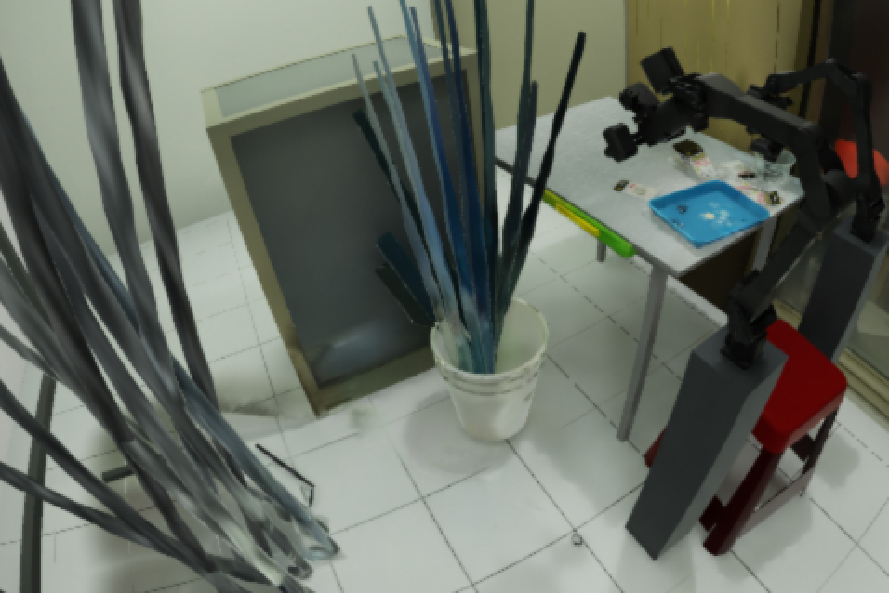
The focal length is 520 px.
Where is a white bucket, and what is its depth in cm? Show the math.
Position in the image: (504, 406)
Endpoints: (448, 387), (546, 356)
Size in pixels = √((546 − 448)² + (387 − 356)²) = 103 px
Physical size ≈ 28.7 cm
Depth = focal length × physical size ÷ size in pixels = 520 × 28.7 ÷ 103 = 144.9 cm
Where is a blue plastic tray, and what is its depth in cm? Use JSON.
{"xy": [713, 207], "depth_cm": 113.7}
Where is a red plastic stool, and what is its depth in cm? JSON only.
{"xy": [804, 382], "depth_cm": 91.6}
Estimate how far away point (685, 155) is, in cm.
129.4
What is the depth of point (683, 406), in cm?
85.1
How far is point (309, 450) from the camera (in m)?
1.626
